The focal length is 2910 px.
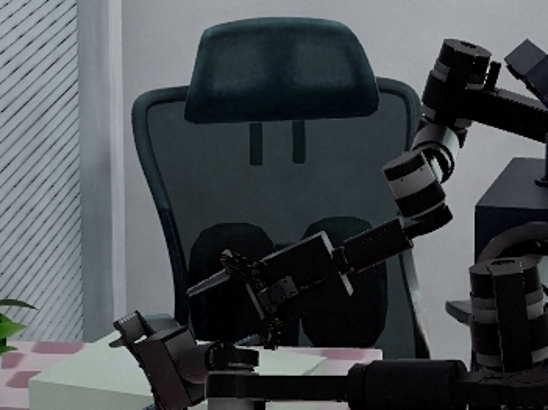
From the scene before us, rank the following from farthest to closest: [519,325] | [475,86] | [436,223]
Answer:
[475,86], [436,223], [519,325]

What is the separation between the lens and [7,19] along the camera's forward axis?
4.783m

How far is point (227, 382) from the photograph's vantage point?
11.140ft

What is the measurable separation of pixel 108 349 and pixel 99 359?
4.3 cm

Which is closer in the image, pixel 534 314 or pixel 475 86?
pixel 534 314

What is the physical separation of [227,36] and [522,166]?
135.1cm

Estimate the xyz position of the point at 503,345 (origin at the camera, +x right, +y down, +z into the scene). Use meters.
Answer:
(0.272, 0.166, 3.442)

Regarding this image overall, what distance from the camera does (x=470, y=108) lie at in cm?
421.8

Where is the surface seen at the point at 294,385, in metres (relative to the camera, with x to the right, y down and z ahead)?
(0.024, 0.210, 3.374)

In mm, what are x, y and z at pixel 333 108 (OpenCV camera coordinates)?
(107, -175, 5258)

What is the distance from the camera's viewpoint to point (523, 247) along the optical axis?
144.70 inches

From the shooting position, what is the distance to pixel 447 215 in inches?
153.29

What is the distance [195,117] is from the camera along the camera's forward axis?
17.081 feet

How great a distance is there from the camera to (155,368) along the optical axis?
3.610m

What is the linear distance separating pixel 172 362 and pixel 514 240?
0.473 metres

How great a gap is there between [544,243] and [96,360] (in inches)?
25.48

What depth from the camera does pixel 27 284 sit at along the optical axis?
5018mm

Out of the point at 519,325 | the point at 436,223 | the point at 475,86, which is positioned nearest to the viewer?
the point at 519,325

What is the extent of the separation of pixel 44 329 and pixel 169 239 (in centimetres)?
27.6

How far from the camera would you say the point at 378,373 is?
331.6 cm

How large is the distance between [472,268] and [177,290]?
1.722m
